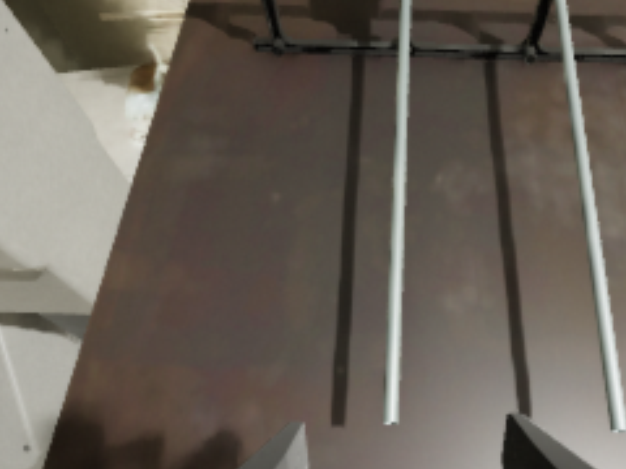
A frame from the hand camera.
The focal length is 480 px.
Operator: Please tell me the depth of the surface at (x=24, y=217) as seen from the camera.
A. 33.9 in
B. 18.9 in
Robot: B. 18.9 in
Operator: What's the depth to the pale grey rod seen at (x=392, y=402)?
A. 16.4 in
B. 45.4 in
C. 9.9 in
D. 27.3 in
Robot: C. 9.9 in
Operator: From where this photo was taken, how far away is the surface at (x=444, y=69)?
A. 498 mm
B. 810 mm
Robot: A. 498 mm
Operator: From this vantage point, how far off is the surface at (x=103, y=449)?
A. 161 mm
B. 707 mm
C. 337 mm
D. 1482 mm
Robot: C. 337 mm
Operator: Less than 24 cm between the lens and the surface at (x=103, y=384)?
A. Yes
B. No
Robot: B. No
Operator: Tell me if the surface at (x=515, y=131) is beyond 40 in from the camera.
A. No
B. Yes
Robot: A. No
